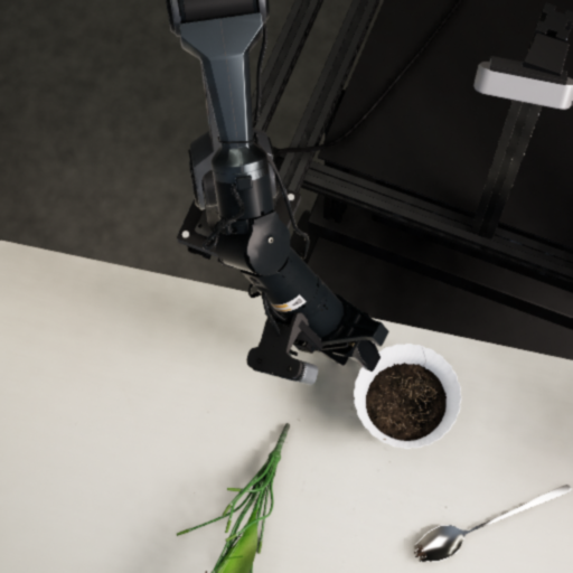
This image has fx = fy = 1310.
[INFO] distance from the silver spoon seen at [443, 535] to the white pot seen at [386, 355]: 0.7 feet
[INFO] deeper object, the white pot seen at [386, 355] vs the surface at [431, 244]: the surface at [431, 244]
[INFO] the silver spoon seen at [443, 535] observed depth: 5.0 feet
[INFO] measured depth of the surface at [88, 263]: 5.4 feet
